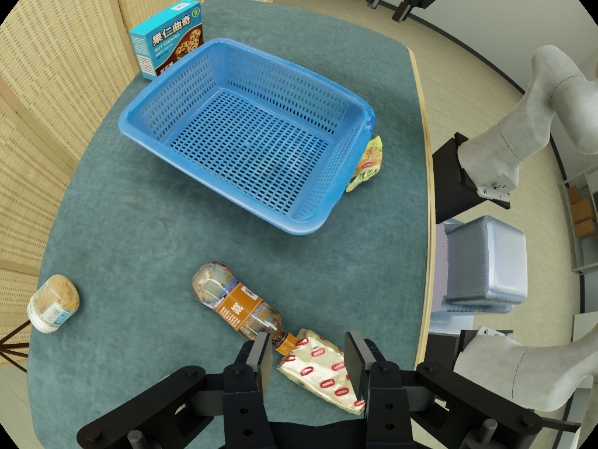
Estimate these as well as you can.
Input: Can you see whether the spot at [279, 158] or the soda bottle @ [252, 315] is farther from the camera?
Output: The spot at [279, 158]
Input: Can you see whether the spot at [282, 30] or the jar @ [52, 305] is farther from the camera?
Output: The spot at [282, 30]
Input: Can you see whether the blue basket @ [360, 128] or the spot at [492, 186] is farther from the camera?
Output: The spot at [492, 186]
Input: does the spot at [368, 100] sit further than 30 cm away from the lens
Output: Yes
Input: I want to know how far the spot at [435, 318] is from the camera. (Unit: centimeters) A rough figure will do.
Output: 75 cm
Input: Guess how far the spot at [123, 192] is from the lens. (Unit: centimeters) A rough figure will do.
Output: 35 cm
